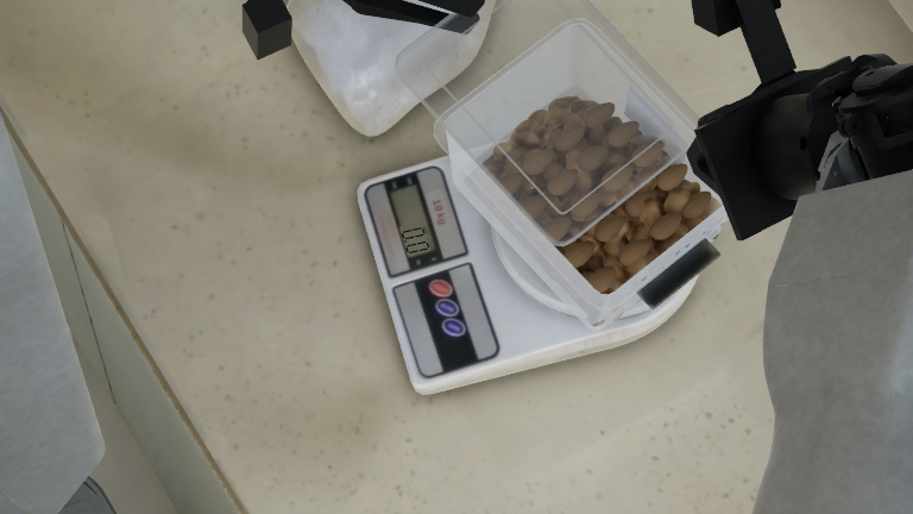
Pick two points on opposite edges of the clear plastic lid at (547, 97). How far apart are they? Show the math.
True size ≈ 12.8 cm
Endpoints: (476, 163), (619, 32)
Size in the image = √((619 − 476)² + (163 − 32)²) = 194 px
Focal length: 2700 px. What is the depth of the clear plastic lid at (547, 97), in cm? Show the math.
Distance from the camera = focal length × true size ÷ size in the image = 2700 × 12.8 ÷ 194 = 178.1 cm
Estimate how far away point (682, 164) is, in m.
1.724
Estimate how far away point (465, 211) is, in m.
1.789
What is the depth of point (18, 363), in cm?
123.2
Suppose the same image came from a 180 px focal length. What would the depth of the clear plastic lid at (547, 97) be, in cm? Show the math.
Distance from the camera = focal length × true size ÷ size in the image = 180 × 12.8 ÷ 194 = 11.9 cm
